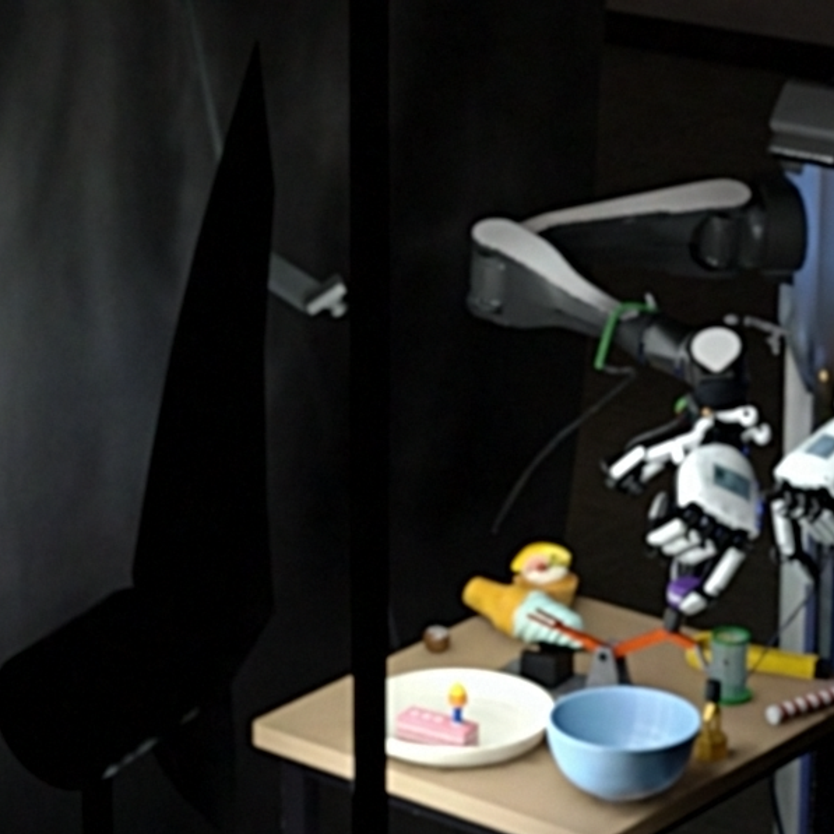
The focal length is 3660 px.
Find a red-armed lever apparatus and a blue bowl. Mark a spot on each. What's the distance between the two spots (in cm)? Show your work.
Red-armed lever apparatus: at (556, 664), depth: about 371.2 cm
Blue bowl: at (644, 742), depth: about 356.7 cm
Difference in the image plane: about 10.9 cm
Depth difference = 371.2 - 356.7 = 14.5 cm
Straight-line distance = sqrt(difference in the image plane^2 + depth difference^2) = sqrt(10.9^2 + 14.5^2) = 18.1 cm
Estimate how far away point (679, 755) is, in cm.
346.1
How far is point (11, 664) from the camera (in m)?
2.944
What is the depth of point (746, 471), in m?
3.730
